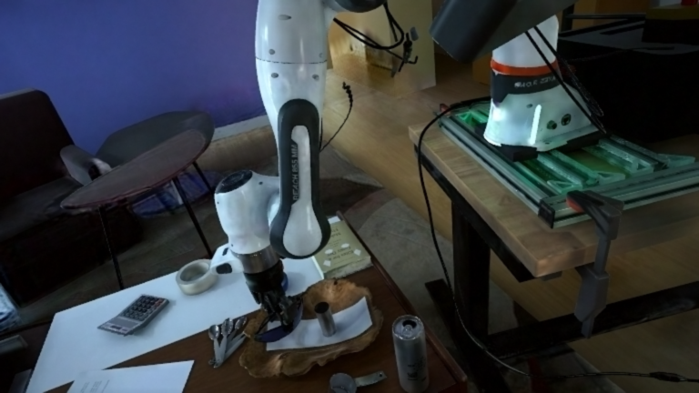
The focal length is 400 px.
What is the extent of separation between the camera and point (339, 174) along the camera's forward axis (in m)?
2.513

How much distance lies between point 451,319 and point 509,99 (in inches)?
29.08

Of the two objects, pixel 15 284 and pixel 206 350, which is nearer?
pixel 206 350

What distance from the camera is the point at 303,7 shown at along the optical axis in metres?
0.549

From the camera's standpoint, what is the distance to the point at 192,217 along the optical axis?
5.662 ft

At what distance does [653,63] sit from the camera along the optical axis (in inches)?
25.13

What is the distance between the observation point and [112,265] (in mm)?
2031

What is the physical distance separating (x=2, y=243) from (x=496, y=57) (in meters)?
2.088

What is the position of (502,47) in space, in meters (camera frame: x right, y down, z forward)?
(0.279, -0.271, 0.721)

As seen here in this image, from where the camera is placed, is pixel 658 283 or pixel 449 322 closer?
pixel 449 322

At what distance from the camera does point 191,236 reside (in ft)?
7.061

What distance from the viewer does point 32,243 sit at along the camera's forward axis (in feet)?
5.855

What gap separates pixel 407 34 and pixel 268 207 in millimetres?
358

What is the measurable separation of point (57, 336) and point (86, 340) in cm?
10.0

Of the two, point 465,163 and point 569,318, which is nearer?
point 465,163

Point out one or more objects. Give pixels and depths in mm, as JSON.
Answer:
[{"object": "grey calculator", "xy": [148, 309], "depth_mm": 1055}, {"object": "brown bowl", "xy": [299, 360], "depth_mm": 817}, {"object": "silver can", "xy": [415, 339], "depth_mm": 674}, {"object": "cream tape roll", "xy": [197, 284], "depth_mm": 1084}]

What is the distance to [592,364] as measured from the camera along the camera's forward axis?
1.181 m

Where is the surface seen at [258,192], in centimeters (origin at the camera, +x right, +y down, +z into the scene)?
(-15.6, -0.7, 68.4)
